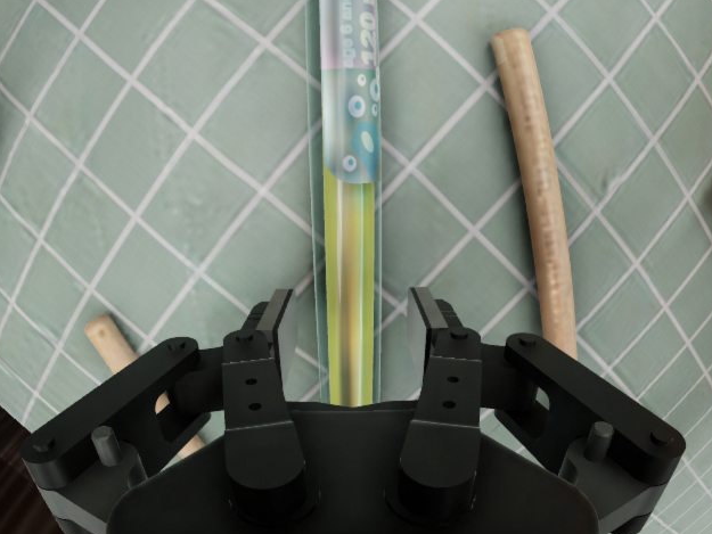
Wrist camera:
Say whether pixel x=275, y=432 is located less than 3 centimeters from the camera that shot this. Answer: No.
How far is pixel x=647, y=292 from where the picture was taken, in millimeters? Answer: About 189 millimeters.
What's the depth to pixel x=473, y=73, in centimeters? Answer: Depth: 15.7 centimeters.
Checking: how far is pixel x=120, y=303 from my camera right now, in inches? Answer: Around 7.3 inches.
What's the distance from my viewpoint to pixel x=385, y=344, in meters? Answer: 0.193 meters or so.
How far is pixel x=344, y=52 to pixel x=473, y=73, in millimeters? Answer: About 59 millimeters, straight-line.
